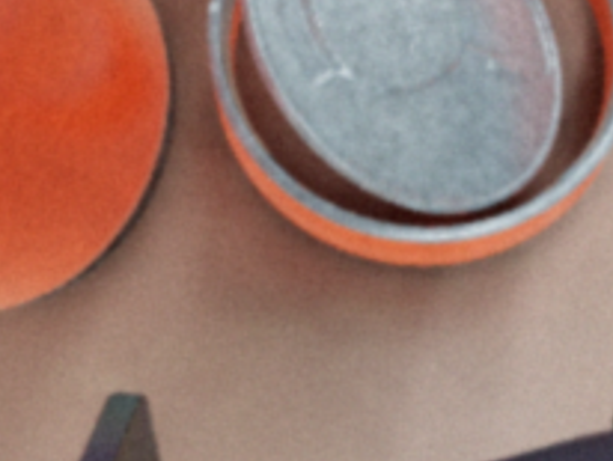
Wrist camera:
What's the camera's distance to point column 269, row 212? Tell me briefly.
12.1 inches or so.
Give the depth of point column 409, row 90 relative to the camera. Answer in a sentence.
It's about 9.6 inches away.
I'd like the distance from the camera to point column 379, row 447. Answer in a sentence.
Point column 379, row 447 sits about 11.6 inches away.
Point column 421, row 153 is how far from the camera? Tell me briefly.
Roughly 9.6 inches from the viewpoint.
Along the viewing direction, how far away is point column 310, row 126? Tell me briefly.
Roughly 9.0 inches from the viewpoint.
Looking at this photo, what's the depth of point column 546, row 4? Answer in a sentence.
It's about 11.9 inches away.
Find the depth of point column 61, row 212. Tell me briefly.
9.3 inches, roughly.
